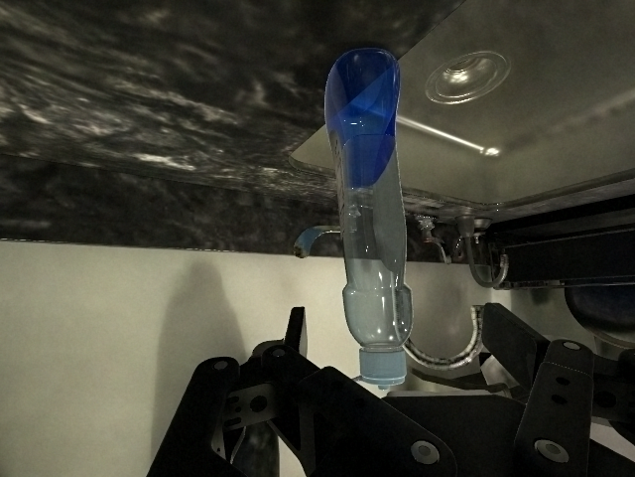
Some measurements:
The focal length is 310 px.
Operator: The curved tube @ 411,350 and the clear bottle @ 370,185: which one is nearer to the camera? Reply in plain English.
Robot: The clear bottle is closest.
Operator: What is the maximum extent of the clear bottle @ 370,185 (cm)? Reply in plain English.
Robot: It's 20.7 cm long.
